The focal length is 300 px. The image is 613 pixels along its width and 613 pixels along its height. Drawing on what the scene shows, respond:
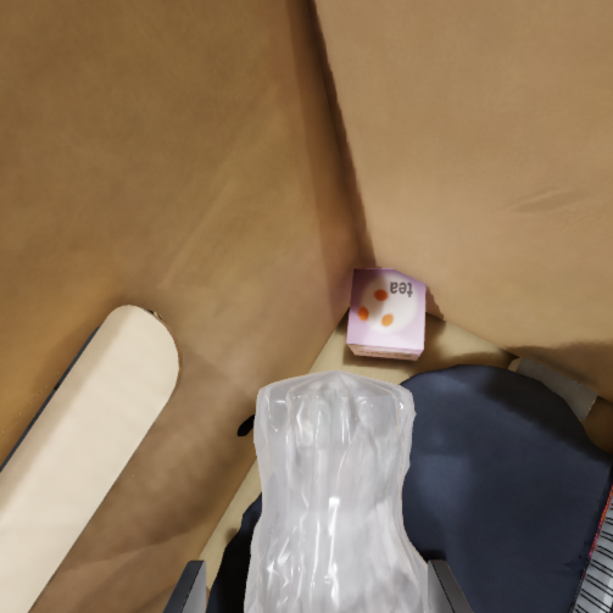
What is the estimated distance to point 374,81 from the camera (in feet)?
0.335

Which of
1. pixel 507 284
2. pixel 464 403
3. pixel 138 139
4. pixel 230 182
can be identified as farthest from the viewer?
pixel 464 403

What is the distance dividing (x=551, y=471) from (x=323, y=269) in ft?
0.621

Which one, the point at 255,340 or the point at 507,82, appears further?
the point at 255,340

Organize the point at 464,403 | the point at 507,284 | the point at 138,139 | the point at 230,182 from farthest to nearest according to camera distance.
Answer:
the point at 464,403 → the point at 507,284 → the point at 230,182 → the point at 138,139

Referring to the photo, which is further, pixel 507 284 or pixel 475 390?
pixel 475 390

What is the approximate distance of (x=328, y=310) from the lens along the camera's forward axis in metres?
0.244

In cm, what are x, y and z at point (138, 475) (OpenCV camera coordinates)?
(-7.8, 8.0, 13.8)

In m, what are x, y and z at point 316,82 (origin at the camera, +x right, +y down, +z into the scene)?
(0.004, -0.079, 0.112)

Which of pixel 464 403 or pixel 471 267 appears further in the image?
pixel 464 403

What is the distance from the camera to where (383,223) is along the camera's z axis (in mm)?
178

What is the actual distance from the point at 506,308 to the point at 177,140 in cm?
19.0

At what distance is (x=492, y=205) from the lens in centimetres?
11.8

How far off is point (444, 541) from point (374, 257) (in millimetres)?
197

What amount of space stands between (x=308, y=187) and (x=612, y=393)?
24.3 cm

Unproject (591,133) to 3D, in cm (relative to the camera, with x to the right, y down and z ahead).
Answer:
(7.3, -4.4, 7.8)

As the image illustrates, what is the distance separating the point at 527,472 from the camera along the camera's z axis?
0.594ft

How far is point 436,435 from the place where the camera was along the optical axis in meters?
0.201

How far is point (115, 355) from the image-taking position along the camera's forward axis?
3.39 inches

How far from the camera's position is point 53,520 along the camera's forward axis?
0.260 feet

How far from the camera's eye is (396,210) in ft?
0.519

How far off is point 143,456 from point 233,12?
0.528ft

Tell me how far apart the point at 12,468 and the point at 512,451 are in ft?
0.795
